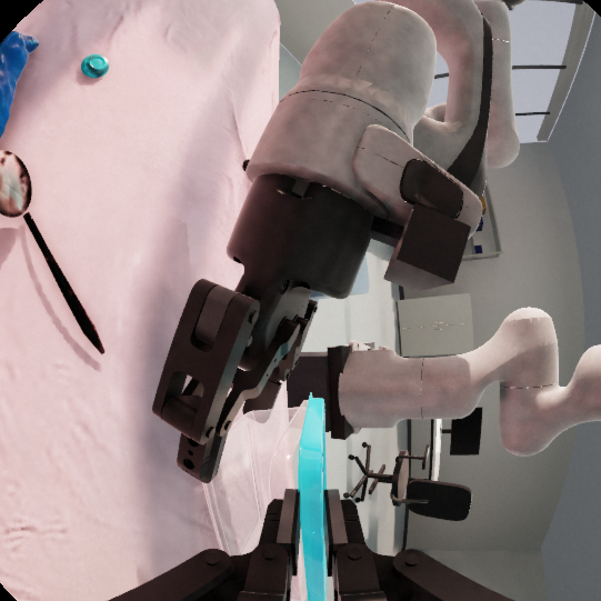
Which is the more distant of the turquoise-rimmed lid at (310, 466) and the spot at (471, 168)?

The spot at (471, 168)

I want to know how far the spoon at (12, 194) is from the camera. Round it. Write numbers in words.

Eleven centimetres

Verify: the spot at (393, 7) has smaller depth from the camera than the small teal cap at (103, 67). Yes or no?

Yes

